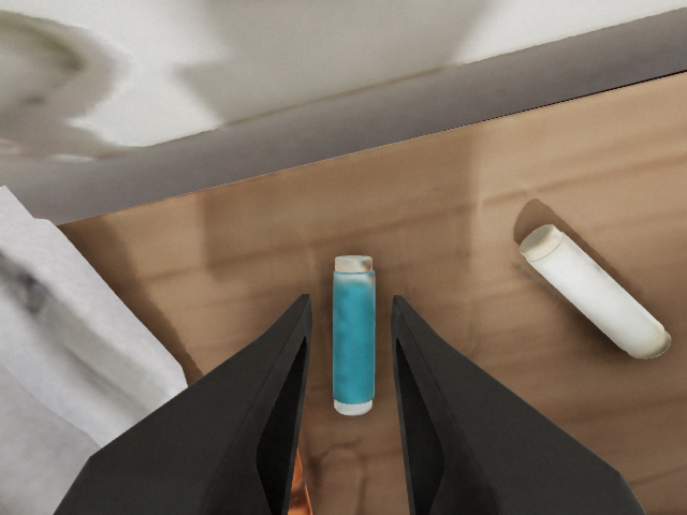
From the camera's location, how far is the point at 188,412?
0.054m

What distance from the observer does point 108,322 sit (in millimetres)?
124

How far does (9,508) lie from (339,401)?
9.3cm

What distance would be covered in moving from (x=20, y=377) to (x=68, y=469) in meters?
0.039

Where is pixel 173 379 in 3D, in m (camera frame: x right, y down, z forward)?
(-0.067, 0.048, 0.130)

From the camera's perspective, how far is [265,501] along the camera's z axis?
6.7cm

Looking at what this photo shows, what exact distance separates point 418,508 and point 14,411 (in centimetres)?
11.7

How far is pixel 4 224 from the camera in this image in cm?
12.0

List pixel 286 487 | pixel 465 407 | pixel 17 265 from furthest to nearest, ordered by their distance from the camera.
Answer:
1. pixel 17 265
2. pixel 286 487
3. pixel 465 407

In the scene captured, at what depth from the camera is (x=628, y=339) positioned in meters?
0.118

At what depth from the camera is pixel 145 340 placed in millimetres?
132

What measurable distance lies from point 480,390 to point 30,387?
0.144m

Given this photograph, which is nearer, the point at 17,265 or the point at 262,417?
the point at 262,417

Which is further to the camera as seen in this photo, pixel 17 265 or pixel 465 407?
pixel 17 265

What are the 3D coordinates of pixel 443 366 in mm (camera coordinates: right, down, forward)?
(21, 23, 68)

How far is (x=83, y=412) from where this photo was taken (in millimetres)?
116

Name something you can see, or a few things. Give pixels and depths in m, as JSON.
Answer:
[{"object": "teal thread spool", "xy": [356, 314], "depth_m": 0.118}, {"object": "white thread spool", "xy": [644, 339], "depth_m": 0.116}]

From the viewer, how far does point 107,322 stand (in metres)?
0.124
